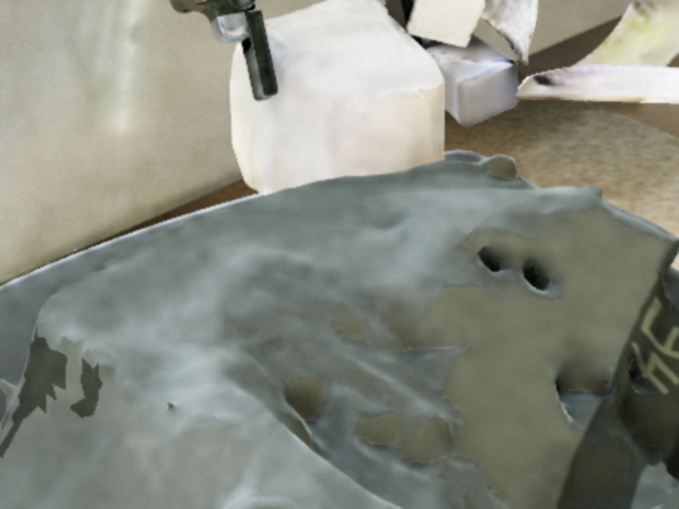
Which object has the greater depth, pixel (318, 202) or pixel (235, 179)? Return JSON. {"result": "pixel (235, 179)"}
how far away is pixel (296, 181) from the camera in this shot
Report lengths in inches. Return JSON. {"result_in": 43.8}
Give me the depth of pixel (351, 72). Report lengths in inches. Return JSON. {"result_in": 42.9}
So how far away from us is pixel (388, 32) in this picture? Report lengths in inches. Return JSON. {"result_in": 44.6}
What's the depth to pixel (338, 15)? Report lengths in inches. Return JSON. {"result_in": 45.5}
Give the depth of pixel (287, 60) relative to the camera. Report lengths in inches. Return JSON. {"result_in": 43.9}
Tell me how far it is between pixel (235, 179) and pixel (318, 202). Report lengths in inches. Return JSON. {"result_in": 41.6}
